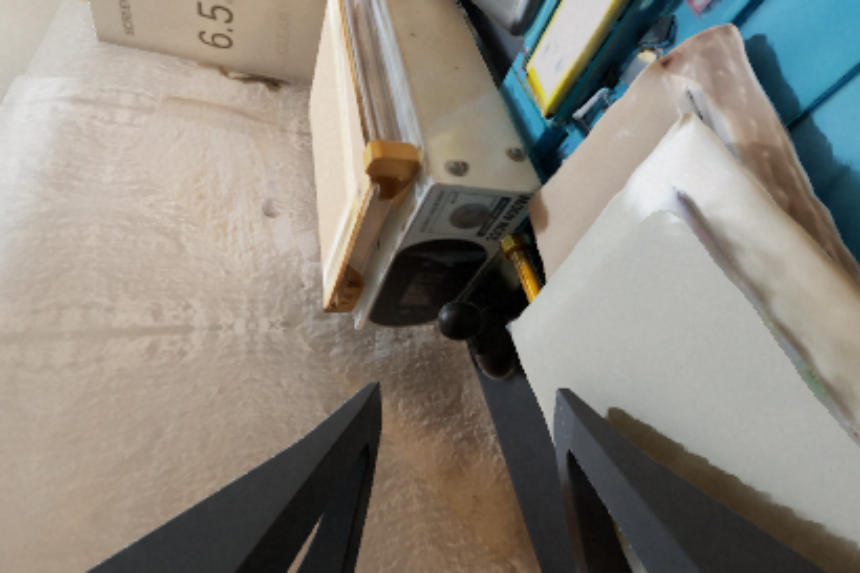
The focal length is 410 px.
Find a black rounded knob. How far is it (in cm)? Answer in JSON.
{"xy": [489, 322], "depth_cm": 24.2}
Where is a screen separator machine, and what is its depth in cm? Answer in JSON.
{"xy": [399, 177], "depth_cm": 17.6}
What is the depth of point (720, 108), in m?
0.115
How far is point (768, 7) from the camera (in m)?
0.123
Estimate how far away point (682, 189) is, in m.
0.096
